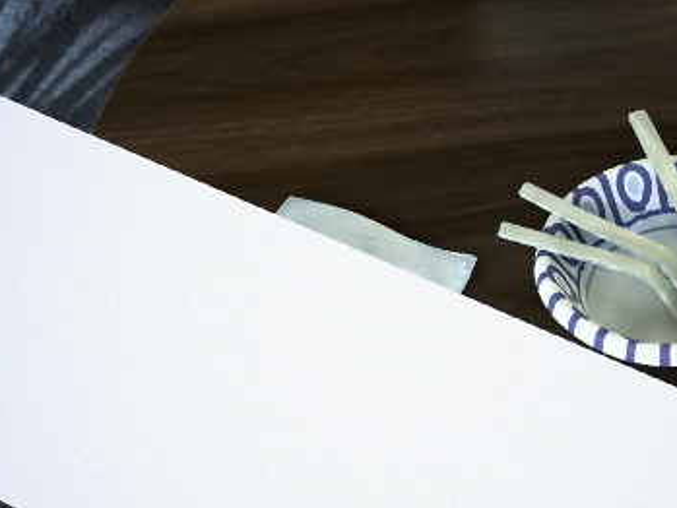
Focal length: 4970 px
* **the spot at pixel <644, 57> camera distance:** 2.8 m
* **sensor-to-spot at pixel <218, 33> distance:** 2.8 m
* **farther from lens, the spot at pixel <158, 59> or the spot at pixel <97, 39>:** The spot at pixel <97, 39>
